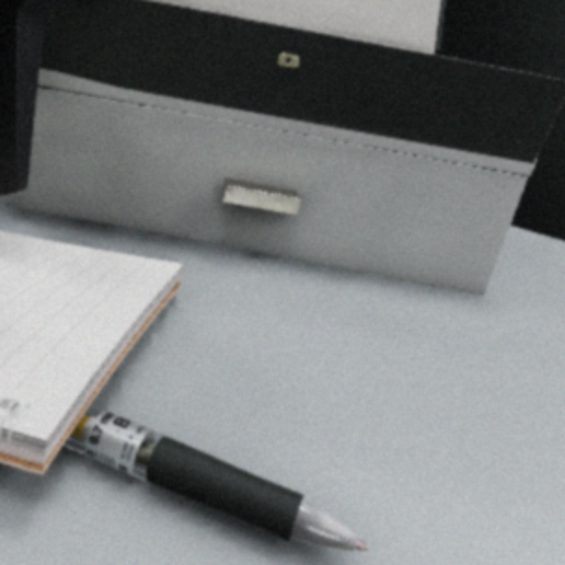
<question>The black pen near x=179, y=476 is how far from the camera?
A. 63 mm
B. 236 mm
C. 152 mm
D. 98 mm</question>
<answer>C</answer>
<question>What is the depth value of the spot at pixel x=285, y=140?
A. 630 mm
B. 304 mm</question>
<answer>B</answer>
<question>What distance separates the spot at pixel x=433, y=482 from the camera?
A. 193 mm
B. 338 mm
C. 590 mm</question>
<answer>A</answer>
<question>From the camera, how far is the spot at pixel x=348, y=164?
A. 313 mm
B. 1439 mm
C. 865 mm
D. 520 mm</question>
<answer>A</answer>
